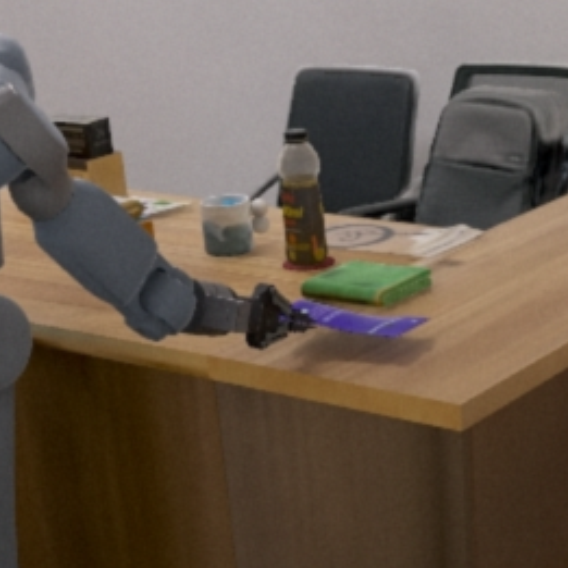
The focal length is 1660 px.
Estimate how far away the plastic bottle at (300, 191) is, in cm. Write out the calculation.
True span ≈ 21.3 cm
Edge pixels: (296, 140), (308, 265)
Span in the image = √((308 - 296)² + (265 - 140)²) = 126 px
Distance = focal length × true span / span in the image = 1660 × 21.3 / 126 = 280.6 cm
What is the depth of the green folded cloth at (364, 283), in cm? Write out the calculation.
True span ≈ 19.2 cm
Edge pixels: (306, 278), (424, 289)
Span in the image = √((424 - 306)² + (289 - 278)²) = 119 px
Distance = focal length × true span / span in the image = 1660 × 19.2 / 119 = 267.8 cm
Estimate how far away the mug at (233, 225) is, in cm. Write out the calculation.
True span ≈ 12.5 cm
Edge pixels: (202, 225), (269, 225)
Span in the image = 269 - 202 = 67 px
Distance = focal length × true span / span in the image = 1660 × 12.5 / 67 = 309.7 cm
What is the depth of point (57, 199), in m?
1.966
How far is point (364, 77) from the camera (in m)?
4.235
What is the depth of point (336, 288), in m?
2.663
